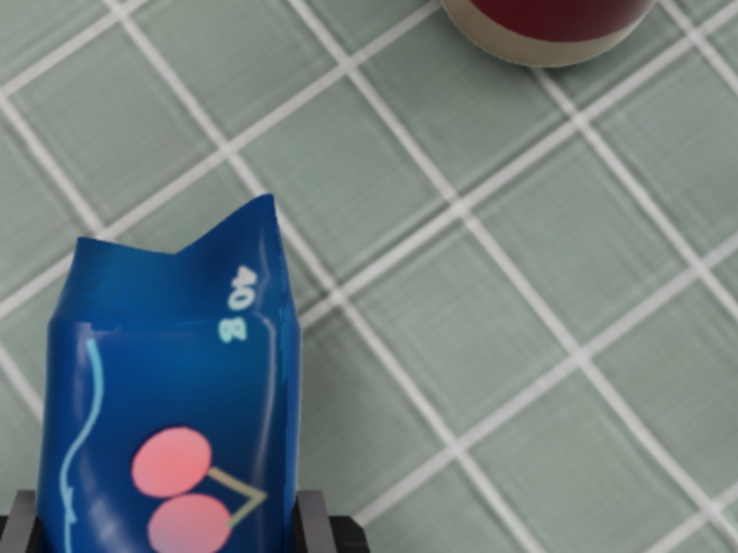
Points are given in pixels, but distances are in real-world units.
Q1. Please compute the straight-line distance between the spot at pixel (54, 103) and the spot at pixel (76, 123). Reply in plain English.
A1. distance from the spot at pixel (54, 103) to the spot at pixel (76, 123) is roughly 0.8cm

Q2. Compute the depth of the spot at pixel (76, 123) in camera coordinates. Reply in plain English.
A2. The spot at pixel (76, 123) appears at a camera distance of 26.8cm.

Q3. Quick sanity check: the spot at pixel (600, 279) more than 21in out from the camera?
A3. No.

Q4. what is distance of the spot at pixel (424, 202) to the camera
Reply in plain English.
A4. The depth of the spot at pixel (424, 202) is 27.6cm.

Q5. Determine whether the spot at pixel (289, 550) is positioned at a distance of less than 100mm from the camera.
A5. No.

